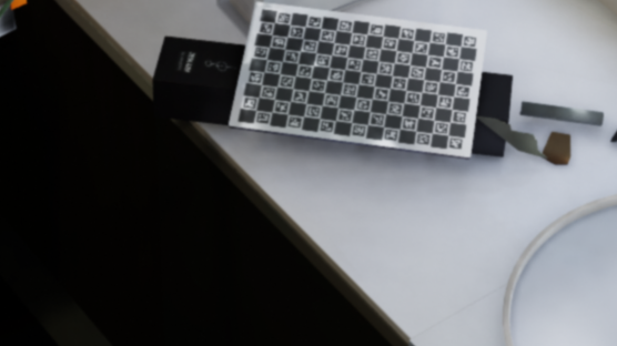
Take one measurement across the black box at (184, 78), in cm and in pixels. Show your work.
Actual span ≈ 10.7 cm
Edge pixels: (153, 75), (237, 85)
Span in the image = √((237 - 153)² + (85 - 75)²) = 85 px
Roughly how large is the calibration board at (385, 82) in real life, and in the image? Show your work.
Actual span ≈ 30.0 cm
Edge pixels: (241, 63), (478, 95)
Span in the image = √((478 - 241)² + (95 - 63)²) = 239 px
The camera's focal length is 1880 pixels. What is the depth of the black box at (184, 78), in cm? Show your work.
Distance = focal length × actual span / span in the image = 1880 × 10.7 / 85 = 236.7 cm
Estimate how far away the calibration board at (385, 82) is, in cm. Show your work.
Distance = focal length × actual span / span in the image = 1880 × 30.0 / 239 = 236.0 cm
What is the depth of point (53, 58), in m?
2.80
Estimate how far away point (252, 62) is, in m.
2.38
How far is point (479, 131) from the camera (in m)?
2.36
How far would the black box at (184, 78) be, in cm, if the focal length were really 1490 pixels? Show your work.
Distance = focal length × actual span / span in the image = 1490 × 10.7 / 85 = 187.6 cm
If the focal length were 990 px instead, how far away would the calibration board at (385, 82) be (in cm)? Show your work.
Distance = focal length × actual span / span in the image = 990 × 30.0 / 239 = 124.3 cm
